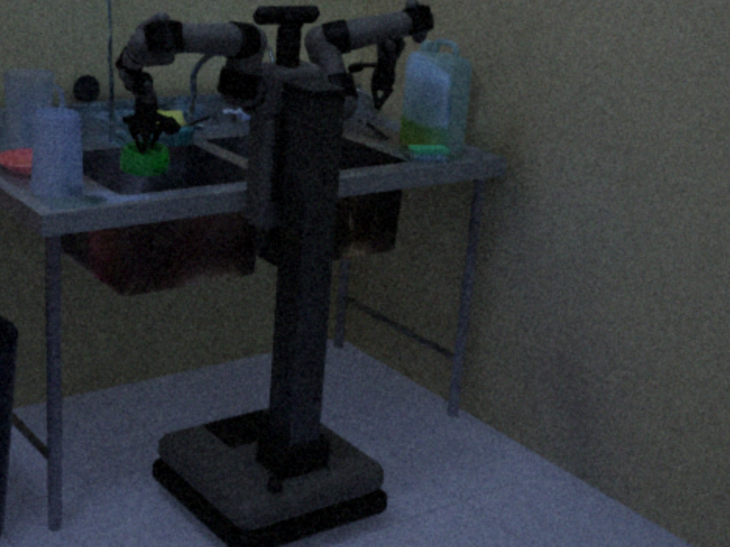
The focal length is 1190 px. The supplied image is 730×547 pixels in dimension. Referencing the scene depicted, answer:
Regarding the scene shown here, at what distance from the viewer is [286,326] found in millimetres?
3052

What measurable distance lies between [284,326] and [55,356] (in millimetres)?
583

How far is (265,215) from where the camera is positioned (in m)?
3.015

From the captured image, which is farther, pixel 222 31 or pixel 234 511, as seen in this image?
pixel 234 511

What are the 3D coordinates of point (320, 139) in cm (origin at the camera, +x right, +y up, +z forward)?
(-10.7, 32.3, 287.2)

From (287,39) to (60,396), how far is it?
1.071 metres

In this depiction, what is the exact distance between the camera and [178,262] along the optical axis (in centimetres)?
323.6

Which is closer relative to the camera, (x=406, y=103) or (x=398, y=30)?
(x=398, y=30)

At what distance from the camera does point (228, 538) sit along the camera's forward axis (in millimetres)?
3056

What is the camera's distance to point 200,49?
2709mm

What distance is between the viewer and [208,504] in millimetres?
3154

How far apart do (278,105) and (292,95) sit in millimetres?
71

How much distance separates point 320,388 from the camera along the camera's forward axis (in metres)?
3.132

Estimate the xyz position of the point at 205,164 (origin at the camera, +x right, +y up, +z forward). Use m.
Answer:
(-0.481, 0.329, 3.579)

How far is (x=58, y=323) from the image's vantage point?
9.693ft

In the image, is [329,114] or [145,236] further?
[145,236]

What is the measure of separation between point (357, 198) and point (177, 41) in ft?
3.397
